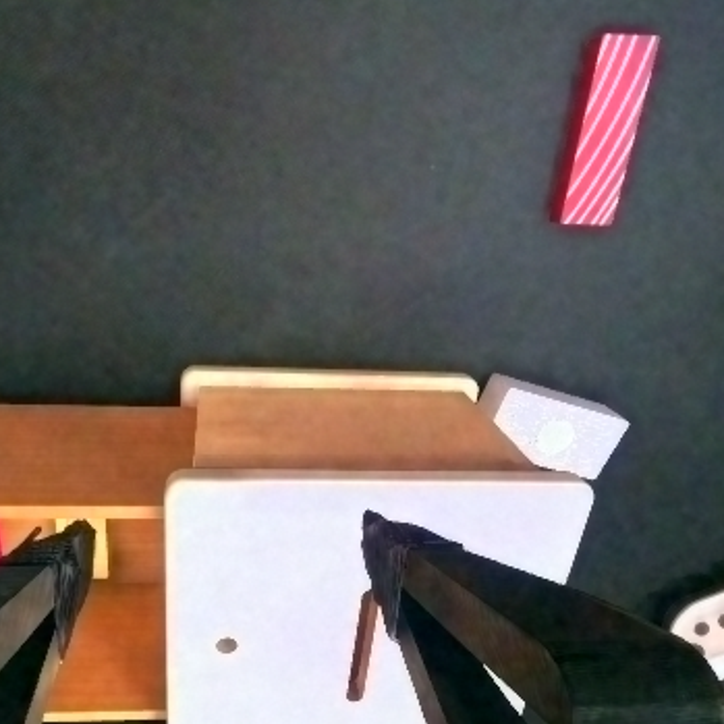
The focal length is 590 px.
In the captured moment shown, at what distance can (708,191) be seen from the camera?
31.5 centimetres

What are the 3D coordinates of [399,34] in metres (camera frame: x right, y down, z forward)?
(0.012, -0.134, 0.255)

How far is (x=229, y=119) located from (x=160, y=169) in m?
0.036

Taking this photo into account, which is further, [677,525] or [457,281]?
[677,525]

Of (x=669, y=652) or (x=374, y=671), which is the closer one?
(x=669, y=652)

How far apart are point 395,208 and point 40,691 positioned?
0.236 meters

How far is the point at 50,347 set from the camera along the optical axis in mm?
262

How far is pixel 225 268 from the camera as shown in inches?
10.64

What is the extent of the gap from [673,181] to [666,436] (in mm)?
140

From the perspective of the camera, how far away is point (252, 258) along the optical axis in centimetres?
27.2

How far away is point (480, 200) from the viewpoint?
0.289m

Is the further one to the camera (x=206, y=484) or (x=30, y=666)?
(x=206, y=484)

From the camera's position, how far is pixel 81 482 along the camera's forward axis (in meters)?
0.206

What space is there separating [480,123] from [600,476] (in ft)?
0.688

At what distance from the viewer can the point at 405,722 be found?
0.811 feet

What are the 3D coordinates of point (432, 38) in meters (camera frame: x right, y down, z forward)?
(0.025, -0.133, 0.259)

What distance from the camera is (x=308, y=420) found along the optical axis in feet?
0.836
